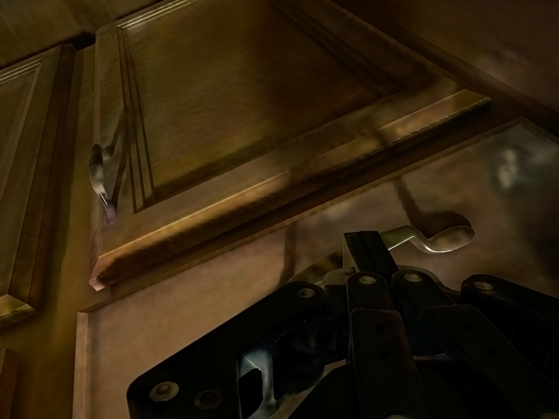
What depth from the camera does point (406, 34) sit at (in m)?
0.439

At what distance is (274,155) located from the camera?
32.0 centimetres

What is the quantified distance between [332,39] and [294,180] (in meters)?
0.206

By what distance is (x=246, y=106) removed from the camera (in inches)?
15.85

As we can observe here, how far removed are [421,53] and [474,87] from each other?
3.18 inches

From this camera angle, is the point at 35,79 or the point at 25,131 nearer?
the point at 25,131

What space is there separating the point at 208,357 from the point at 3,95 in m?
0.689

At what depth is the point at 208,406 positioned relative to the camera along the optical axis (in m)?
0.080

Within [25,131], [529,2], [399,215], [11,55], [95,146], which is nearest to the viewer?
[399,215]

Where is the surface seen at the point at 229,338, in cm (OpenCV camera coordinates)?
(-1.2, 3.0, 10.1)

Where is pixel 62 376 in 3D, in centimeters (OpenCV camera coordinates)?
(-13.3, 10.2, 26.2)

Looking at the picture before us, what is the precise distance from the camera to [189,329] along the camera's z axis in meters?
0.223

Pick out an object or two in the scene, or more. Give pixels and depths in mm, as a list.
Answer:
- brown cabinet door (201,73): 484 mm

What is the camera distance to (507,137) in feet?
0.847

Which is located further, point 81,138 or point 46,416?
point 81,138

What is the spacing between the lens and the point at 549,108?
304 mm

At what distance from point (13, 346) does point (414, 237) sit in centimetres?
27.2

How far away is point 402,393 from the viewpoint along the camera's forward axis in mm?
76
